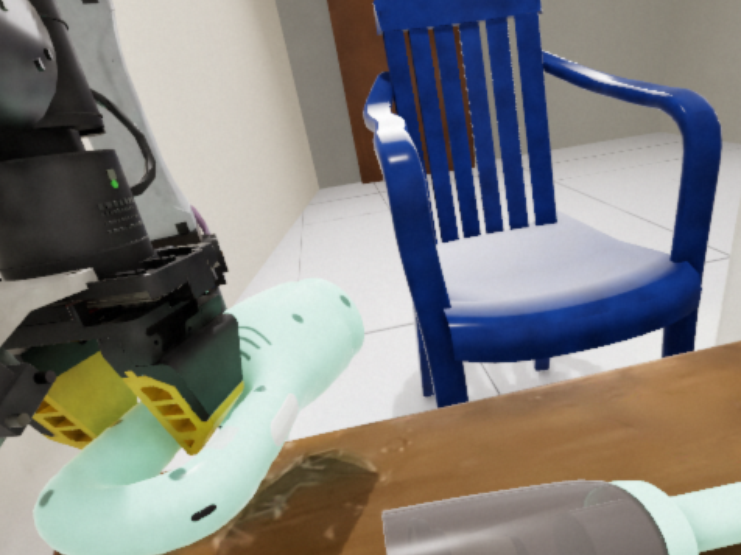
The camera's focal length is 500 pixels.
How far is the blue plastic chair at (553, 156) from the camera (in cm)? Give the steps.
Actual size ≈ 41.5 cm
Edge pixels: (386, 191), (719, 122)
Size in the image = √((719 − 386)² + (191 − 122)²) = 340 px
Distance from the camera = focal length × actual size / size in the image = 500 × 41.5 / 340 = 61.0 cm
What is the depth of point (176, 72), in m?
1.690
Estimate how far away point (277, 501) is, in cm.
38.3
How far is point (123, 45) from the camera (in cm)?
139.5
